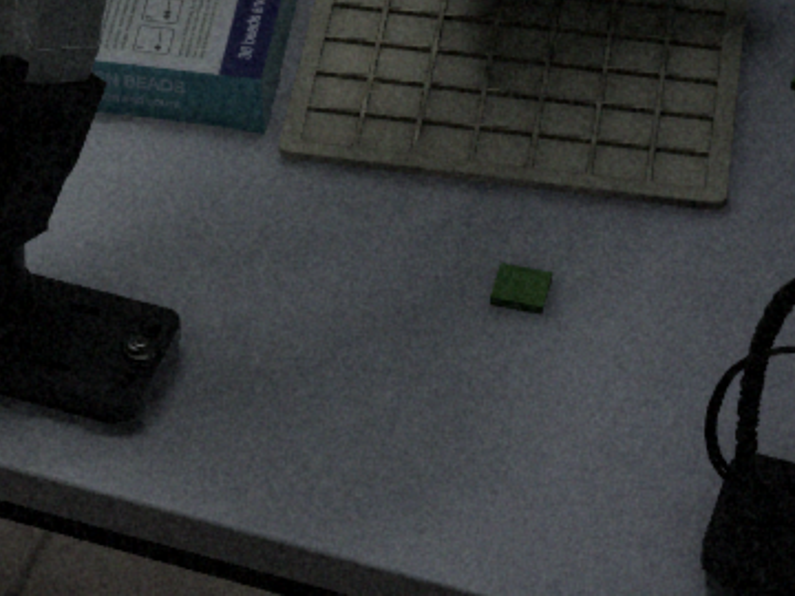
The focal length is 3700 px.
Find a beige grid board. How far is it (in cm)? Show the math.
Location: (645, 23)
Opposite edges: (309, 26), (739, 73)
Apparent size = sqrt((739 - 309)^2 + (73 - 26)^2) = 433 px
Actual size ≈ 21.8 cm
Distance from the camera = focal length * actual size / apparent size = 3700 * 21.8 / 433 = 186.3 cm
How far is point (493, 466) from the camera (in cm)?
166.6
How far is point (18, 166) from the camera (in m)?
1.64
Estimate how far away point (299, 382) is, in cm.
171.0
